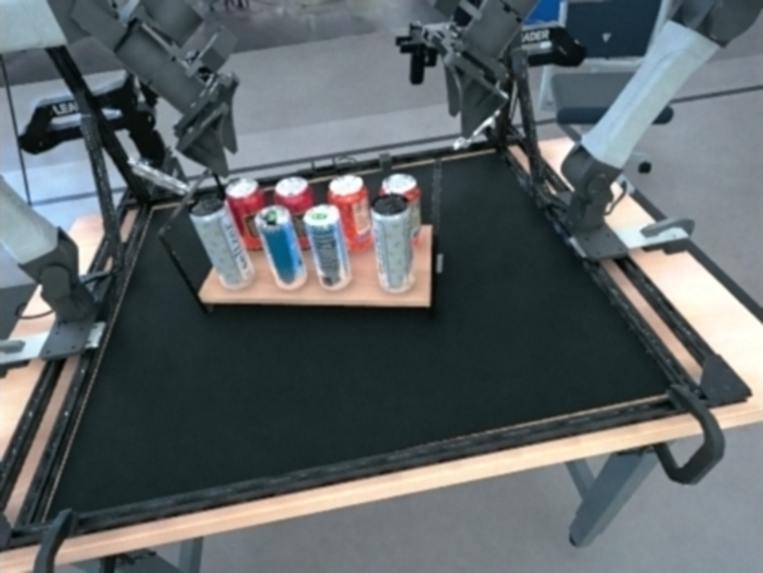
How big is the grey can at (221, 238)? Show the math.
True span ≈ 15.9 cm
Edge pixels: (202, 197), (244, 286)
Span in pixels = √((244 - 202)² + (286 - 197)²) = 98 px
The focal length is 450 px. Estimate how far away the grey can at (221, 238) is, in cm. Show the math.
Distance from the camera = focal length · true span / span in pixels = 450 · 15.9 / 98 = 73.0 cm
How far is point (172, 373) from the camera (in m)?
0.700
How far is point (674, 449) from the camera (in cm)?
137.3
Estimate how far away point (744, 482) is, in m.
1.289
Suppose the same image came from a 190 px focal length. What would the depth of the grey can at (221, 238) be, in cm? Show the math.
Distance from the camera = focal length · true span / span in pixels = 190 · 15.9 / 98 = 30.8 cm
